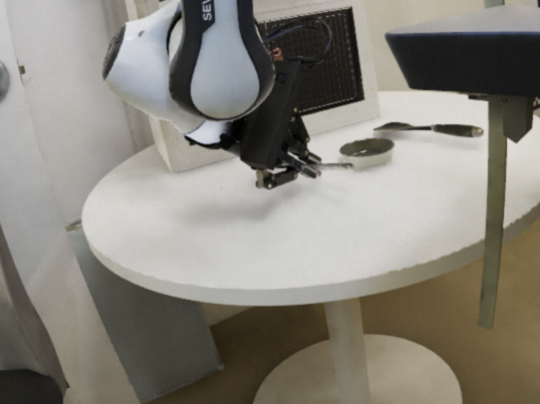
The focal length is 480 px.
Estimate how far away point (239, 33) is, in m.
0.41
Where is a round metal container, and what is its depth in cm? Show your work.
Pixel: (367, 154)
Endpoints: (340, 153), (393, 153)
Span in pixels = 393 − 340 = 53 px
Physical span ≈ 9.4 cm
Distance from the camera = focal length × physical span ÷ span in pixels = 480 × 9.4 ÷ 53 = 85.1 cm
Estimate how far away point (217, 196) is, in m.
0.77
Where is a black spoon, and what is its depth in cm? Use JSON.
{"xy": [450, 129], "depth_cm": 81.9}
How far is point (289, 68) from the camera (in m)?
0.56
